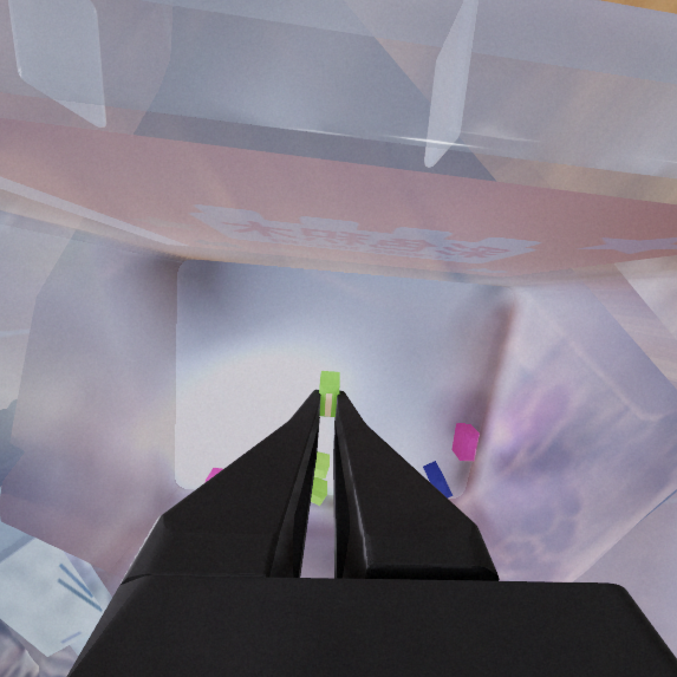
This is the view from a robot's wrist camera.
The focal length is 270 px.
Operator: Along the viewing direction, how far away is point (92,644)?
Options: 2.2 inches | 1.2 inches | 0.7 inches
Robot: 1.2 inches
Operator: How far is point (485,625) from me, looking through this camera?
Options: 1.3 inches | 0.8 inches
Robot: 1.3 inches
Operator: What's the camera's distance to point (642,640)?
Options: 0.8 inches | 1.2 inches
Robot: 1.2 inches
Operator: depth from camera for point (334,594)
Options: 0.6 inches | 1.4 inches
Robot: 1.4 inches
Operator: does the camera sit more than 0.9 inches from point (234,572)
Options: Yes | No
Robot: Yes
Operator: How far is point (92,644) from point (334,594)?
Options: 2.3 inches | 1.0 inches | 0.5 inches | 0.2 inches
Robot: 1.0 inches
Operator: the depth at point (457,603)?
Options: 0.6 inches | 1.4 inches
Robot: 1.4 inches
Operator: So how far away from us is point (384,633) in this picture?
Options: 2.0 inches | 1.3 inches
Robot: 1.3 inches
